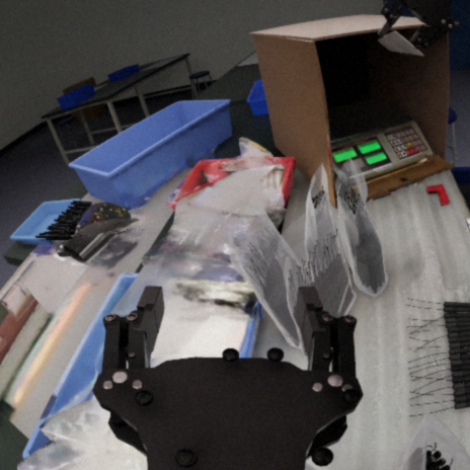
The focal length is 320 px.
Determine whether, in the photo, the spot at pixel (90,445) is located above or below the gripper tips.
below
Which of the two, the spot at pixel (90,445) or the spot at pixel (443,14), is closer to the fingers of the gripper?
the spot at pixel (90,445)
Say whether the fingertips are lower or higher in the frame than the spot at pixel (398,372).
higher
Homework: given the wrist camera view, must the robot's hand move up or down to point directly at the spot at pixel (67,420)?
down
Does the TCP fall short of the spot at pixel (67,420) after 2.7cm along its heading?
yes
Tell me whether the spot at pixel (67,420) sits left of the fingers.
yes
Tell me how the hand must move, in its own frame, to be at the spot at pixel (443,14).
right: 24.9cm, then up: 21.1cm, then forward: 20.7cm
